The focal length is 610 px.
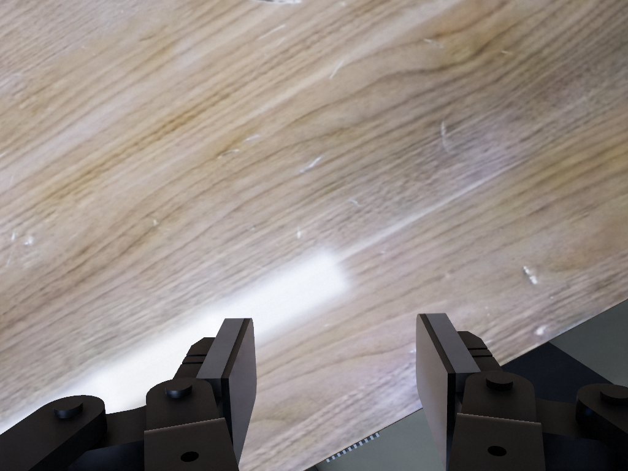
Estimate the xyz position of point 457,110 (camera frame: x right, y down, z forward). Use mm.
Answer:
(90, -79, 383)

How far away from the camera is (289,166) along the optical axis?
38.9 cm

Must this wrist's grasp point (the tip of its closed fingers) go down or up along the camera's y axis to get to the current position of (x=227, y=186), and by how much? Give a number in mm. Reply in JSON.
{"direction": "up", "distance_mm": 62}

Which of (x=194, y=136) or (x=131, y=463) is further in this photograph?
(x=194, y=136)

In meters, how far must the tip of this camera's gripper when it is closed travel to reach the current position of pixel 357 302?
0.24

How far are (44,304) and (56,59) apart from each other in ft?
0.52

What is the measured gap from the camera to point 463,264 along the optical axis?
15.28 inches

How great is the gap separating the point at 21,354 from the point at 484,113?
0.34m

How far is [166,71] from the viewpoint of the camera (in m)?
0.39

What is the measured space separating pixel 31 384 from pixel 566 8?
16.44 inches

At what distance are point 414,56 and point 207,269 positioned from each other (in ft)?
0.62

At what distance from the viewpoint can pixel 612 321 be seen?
4.091 feet

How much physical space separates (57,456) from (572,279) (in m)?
0.35

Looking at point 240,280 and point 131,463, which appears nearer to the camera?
point 131,463

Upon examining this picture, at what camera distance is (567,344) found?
1.25 metres

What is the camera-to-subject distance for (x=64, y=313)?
1.310 ft

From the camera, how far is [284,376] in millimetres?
396

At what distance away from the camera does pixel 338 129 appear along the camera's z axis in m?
0.39

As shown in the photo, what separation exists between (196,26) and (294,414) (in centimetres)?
25.7

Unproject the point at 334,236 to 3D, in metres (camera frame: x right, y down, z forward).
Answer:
(0.013, 0.001, 0.390)

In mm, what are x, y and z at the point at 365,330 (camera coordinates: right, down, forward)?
(33, 61, 393)

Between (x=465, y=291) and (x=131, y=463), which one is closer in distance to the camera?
(x=131, y=463)

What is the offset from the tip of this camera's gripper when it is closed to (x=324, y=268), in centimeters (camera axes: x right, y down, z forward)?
(0.1, -1.0, 23.8)

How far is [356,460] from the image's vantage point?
50.44 inches

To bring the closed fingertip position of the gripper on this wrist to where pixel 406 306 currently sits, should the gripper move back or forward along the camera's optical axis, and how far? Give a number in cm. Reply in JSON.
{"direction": "forward", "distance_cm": 23.8}
